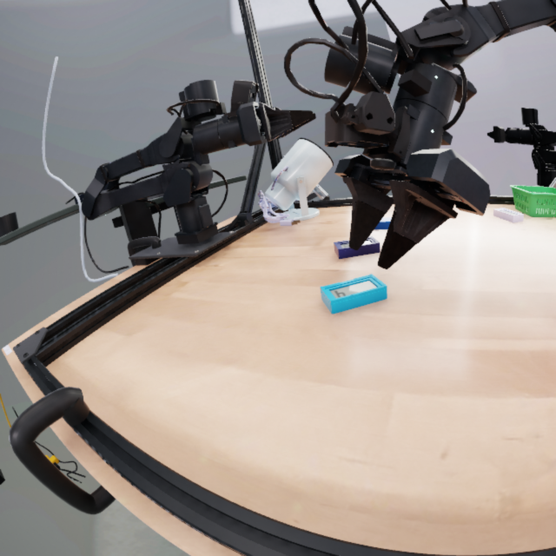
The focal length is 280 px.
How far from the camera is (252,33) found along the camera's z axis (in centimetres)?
58.4

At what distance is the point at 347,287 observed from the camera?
27.6 cm

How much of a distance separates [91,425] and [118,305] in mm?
232

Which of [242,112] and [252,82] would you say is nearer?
[242,112]

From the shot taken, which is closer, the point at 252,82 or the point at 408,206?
the point at 408,206

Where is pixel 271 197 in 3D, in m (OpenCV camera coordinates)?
(-0.015, -0.186, 0.634)

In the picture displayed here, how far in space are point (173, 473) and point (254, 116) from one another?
38.5 cm

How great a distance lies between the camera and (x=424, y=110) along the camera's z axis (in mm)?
195

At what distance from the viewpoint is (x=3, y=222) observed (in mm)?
467

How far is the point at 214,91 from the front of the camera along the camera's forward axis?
1.309 feet

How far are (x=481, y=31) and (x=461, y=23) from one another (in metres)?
0.026

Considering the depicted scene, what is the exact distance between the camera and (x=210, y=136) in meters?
0.417

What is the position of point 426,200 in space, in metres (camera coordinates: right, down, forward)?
(0.110, -0.058, 0.183)

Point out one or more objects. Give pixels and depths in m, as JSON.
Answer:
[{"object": "green basket", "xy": [525, 201], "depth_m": 0.423}, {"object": "white lamp", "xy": [287, 183], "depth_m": 0.610}]

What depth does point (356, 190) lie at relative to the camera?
27.4 centimetres

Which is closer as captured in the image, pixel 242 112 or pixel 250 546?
pixel 250 546

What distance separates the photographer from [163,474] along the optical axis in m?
0.108

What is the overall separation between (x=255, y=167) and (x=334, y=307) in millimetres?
500
